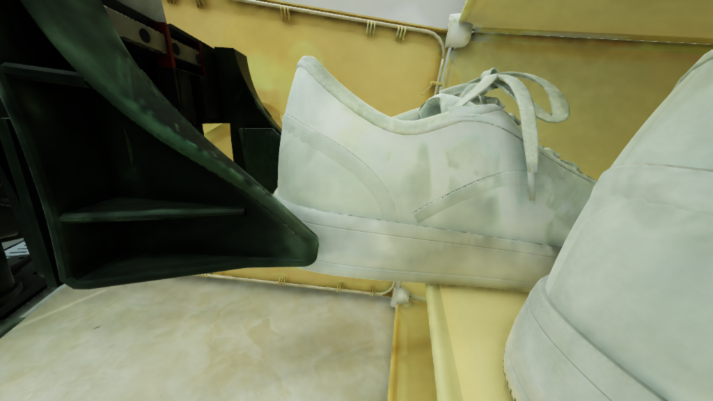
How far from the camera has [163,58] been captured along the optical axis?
0.121m

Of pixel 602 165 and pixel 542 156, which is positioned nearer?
pixel 542 156

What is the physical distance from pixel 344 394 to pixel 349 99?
0.844 feet

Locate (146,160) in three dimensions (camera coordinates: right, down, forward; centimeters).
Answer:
(-7.4, -1.4, 8.2)

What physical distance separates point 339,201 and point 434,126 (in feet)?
0.191

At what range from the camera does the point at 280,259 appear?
0.095m

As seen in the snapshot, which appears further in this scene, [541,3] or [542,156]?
[541,3]

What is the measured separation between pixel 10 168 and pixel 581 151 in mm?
389

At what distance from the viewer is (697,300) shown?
0.041 metres

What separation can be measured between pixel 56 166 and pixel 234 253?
0.056 m

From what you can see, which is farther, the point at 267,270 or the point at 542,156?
the point at 267,270

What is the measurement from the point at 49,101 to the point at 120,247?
52mm

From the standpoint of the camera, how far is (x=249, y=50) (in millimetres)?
255

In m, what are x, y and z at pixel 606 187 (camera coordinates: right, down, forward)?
(0.065, -0.003, 0.060)

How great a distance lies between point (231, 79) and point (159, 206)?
0.393ft

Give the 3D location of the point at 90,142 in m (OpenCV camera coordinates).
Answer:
(-0.086, -0.019, 0.075)

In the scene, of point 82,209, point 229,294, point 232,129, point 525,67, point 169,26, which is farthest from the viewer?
point 229,294

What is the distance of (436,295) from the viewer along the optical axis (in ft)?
0.407

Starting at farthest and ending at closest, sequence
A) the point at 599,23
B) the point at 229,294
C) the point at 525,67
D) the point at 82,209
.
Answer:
the point at 229,294
the point at 525,67
the point at 599,23
the point at 82,209

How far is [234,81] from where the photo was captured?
6.36 inches

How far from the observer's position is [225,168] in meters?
0.080

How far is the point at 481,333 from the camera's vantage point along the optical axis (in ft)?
0.341

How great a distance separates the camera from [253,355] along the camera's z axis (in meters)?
0.244
